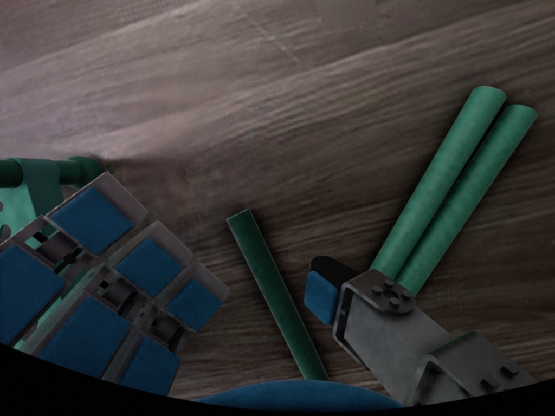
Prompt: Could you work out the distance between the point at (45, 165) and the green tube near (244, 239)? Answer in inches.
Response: approximately 6.0 in

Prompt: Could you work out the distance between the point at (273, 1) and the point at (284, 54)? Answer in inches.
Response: approximately 1.6 in

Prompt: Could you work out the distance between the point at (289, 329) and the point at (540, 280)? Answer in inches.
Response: approximately 7.9 in

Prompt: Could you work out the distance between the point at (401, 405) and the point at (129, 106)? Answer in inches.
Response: approximately 11.0 in

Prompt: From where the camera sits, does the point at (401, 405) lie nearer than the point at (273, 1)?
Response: yes

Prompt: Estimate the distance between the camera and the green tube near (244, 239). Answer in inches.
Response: approximately 8.7 in

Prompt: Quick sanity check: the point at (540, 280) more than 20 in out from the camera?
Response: no

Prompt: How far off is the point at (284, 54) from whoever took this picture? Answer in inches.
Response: approximately 8.6 in

